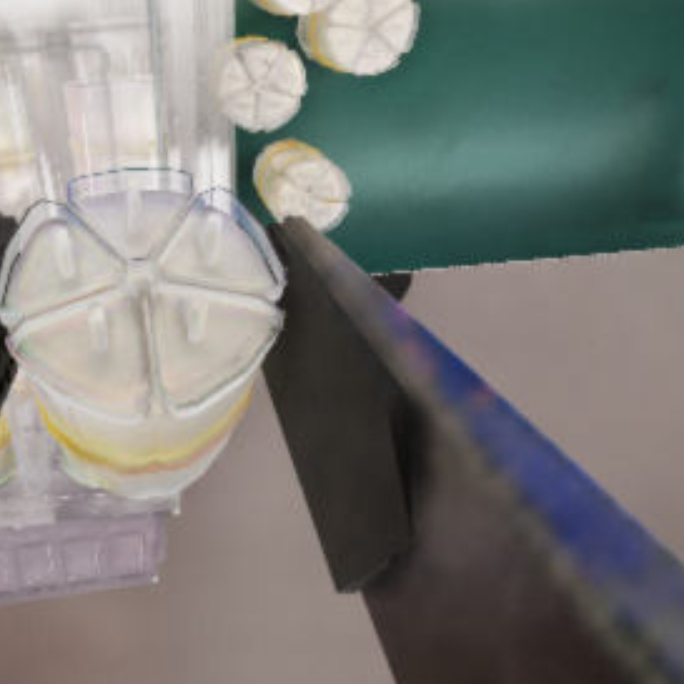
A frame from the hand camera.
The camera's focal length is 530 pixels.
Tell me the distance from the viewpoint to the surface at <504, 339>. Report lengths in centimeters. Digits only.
147
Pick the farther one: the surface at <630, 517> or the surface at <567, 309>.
surface at <567, 309>
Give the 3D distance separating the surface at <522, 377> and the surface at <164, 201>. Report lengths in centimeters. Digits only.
153
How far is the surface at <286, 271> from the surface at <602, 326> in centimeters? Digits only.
156
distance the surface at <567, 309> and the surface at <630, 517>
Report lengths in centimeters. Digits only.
150
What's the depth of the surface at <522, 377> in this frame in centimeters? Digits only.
155
